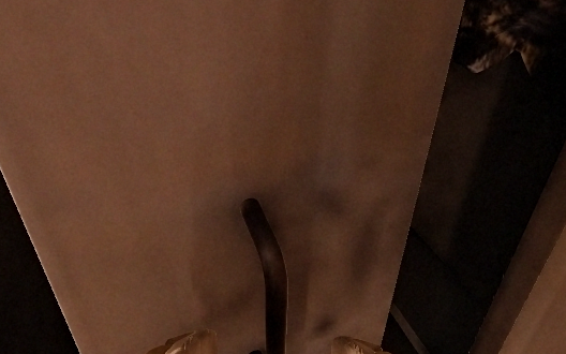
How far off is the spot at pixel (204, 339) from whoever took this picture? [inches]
5.5 in
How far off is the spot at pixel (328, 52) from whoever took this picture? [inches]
5.0 in
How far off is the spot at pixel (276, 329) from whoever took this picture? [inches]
5.4 in
